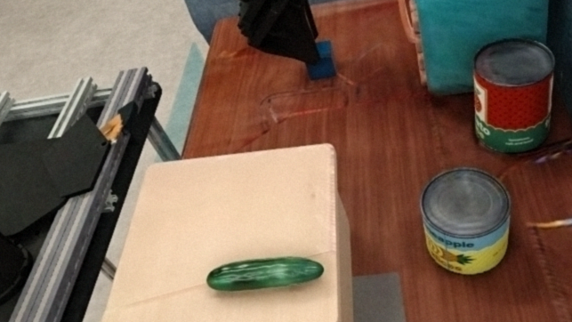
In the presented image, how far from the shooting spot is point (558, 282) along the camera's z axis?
397 millimetres

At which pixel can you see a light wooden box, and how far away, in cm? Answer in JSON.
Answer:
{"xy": [151, 320], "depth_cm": 34.7}

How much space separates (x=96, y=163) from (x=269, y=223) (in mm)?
307

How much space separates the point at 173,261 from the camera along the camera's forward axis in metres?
0.373

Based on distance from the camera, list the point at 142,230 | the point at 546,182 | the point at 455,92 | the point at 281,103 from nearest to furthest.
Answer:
the point at 142,230, the point at 546,182, the point at 455,92, the point at 281,103

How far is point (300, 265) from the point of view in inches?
12.71

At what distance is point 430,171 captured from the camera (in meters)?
0.495

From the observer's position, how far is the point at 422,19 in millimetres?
464

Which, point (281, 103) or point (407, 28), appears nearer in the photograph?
point (407, 28)

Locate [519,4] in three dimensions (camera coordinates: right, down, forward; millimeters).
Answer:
(199, -134, 447)

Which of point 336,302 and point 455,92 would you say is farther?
point 455,92

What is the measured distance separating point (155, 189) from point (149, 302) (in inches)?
3.85

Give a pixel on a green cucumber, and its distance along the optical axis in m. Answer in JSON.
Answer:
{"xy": [305, 268], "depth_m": 0.322}

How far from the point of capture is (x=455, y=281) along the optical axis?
1.378ft

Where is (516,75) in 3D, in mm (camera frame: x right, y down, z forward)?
(191, -71, 437)

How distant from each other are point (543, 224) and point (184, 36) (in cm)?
184.1

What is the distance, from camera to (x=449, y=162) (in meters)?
0.495

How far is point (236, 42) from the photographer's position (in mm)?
724

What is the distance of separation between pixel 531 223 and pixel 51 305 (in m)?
0.425
